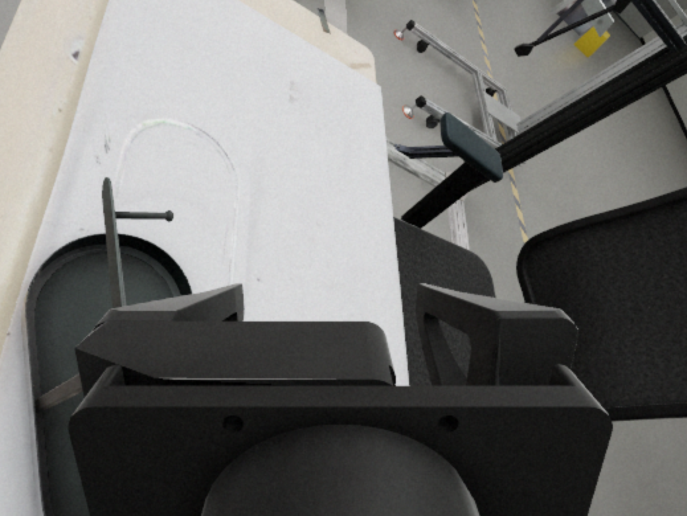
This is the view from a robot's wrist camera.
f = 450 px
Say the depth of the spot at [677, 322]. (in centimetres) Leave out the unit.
100.6
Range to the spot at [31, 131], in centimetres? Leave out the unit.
47.8
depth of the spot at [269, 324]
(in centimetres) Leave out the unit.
10.7
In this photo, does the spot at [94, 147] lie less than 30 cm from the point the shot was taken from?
no
